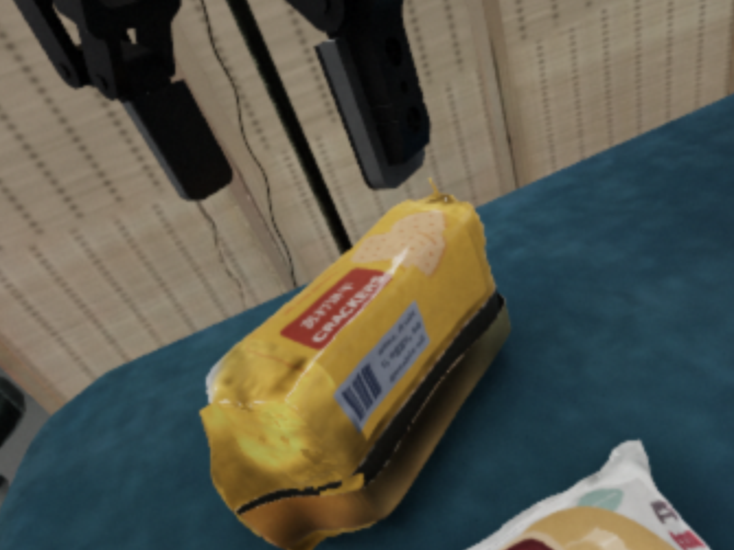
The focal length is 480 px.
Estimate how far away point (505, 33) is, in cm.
87.2
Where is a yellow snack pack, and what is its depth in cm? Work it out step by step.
Position in the image: (426, 325)
Endpoints: (228, 504), (490, 272)
Span in pixels = √((490 - 228)² + (504 - 272)²) = 350 px
Real span ≈ 13.5 cm
Depth = focal length × real span / span in pixels = 480 × 13.5 / 350 = 18.5 cm
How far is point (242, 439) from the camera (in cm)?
14.9
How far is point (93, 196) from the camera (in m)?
0.769
